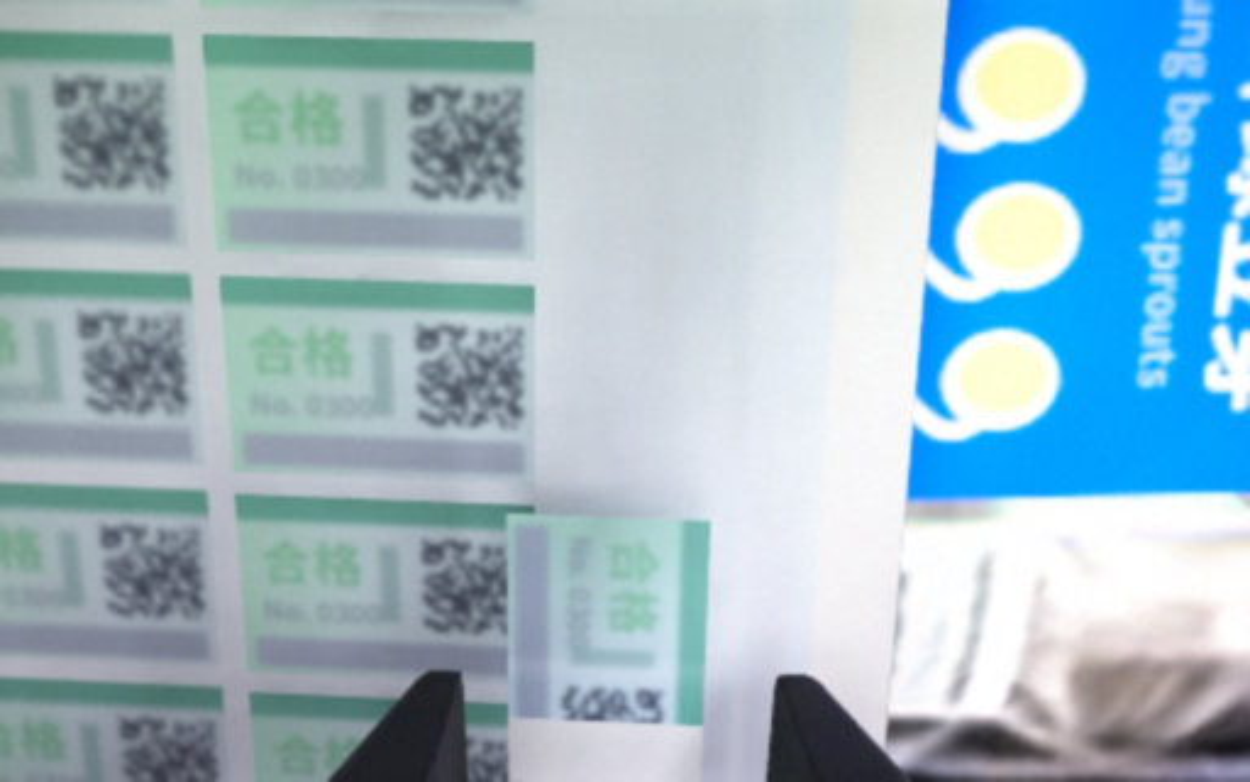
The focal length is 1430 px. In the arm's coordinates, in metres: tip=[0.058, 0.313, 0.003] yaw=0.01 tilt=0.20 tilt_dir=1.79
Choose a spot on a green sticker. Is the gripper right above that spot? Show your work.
Green sticker: at (592, 717)
Where the gripper would land: (622, 673)
Gap right in the picture ≈ -0.002 m
Gap up in the picture ≈ -0.004 m
Picture right, in the arm's axes = (cos(yaw), sin(yaw)) = (cos(0.01), sin(0.01)) = (1.000, 0.010)
Picture up, in the arm's axes = (-sin(yaw), cos(yaw)) = (-0.010, 1.000)
Move = gap right × picture right + gap up × picture up = -0.002 × (1.000, 0.010) + (-0.004) × (-0.010, 1.000) = (-0.002, -0.004) m
Target = tip + move = (0.058, 0.313) + (-0.002, -0.004) = (0.056, 0.309) m
Length of the move = √((-0.002)² + (-0.004)²) = 0.004 m
Lined up (within 0.02 m)? 0.004 < 0.02, so yes
